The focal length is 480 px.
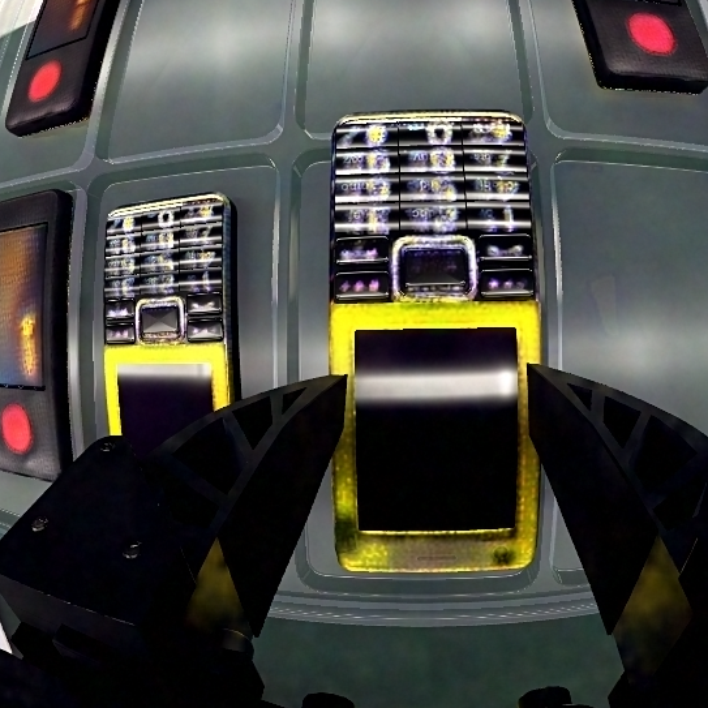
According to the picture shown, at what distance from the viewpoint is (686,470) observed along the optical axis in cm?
6.1

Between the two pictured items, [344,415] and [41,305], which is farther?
[41,305]

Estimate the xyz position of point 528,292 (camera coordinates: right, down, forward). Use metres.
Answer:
(0.044, -0.015, 0.113)

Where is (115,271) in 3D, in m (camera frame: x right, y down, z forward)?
(-0.092, -0.029, 0.164)

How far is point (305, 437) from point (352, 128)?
0.270ft

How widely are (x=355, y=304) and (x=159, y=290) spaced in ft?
0.273

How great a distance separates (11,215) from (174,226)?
0.095m

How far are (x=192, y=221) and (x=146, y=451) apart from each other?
86 millimetres

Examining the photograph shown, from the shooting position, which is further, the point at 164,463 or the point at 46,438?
the point at 46,438

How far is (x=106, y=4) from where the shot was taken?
0.166 meters

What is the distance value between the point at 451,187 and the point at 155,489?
0.098 metres

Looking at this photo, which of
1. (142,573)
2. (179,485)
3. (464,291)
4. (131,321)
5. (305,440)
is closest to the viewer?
(142,573)

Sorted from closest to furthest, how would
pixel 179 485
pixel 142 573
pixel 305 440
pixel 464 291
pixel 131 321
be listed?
1. pixel 142 573
2. pixel 179 485
3. pixel 305 440
4. pixel 464 291
5. pixel 131 321

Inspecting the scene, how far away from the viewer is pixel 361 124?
11.9 centimetres

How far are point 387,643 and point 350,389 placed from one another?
0.403 feet

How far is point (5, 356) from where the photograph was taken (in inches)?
6.88

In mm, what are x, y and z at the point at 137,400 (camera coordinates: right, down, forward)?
(-81, 19, 165)

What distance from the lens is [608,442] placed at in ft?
0.236

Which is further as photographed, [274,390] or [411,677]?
[411,677]

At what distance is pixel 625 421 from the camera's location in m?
0.084

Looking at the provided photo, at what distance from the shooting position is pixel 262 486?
0.075 m

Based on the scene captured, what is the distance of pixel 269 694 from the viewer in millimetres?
180

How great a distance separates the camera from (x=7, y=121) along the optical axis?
174 millimetres
